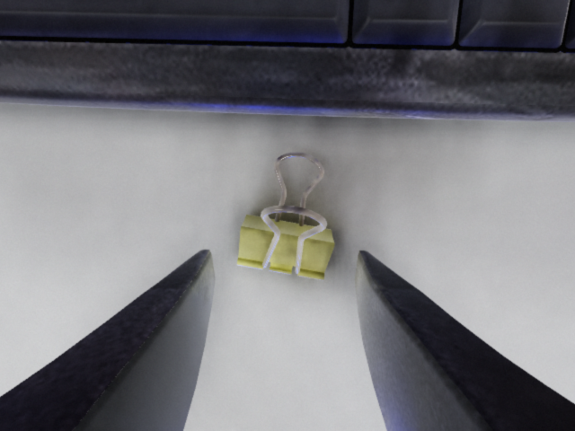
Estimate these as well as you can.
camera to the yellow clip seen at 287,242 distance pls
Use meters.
0.092
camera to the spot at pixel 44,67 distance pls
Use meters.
0.079
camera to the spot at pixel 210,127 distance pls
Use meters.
0.098
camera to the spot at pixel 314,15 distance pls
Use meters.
0.073
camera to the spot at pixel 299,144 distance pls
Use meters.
0.099
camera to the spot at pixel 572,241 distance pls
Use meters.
0.103
